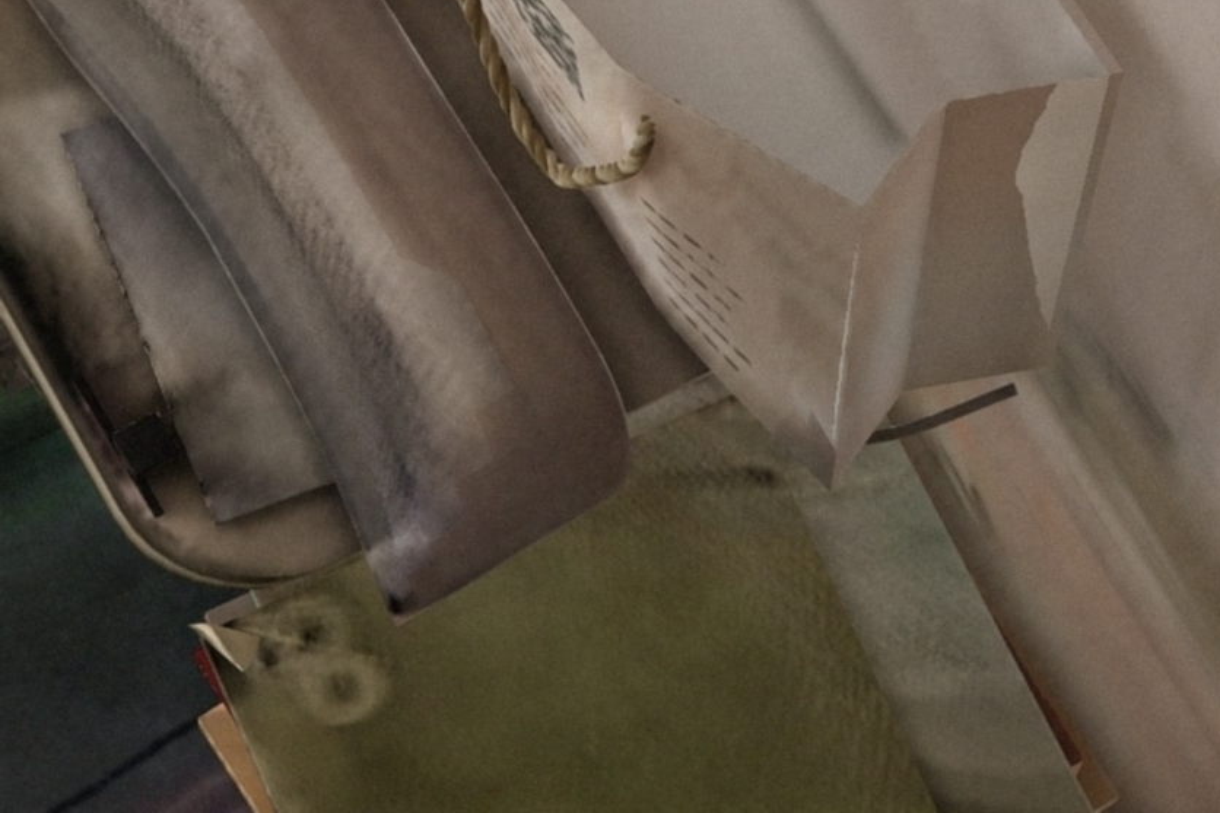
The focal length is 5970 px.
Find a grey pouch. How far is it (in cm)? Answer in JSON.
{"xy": [425, 278], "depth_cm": 175.4}
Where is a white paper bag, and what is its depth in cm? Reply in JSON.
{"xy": [781, 205], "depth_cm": 161.9}
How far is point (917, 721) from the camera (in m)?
1.887
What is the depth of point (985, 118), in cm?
161.9
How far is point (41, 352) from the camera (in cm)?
177.4
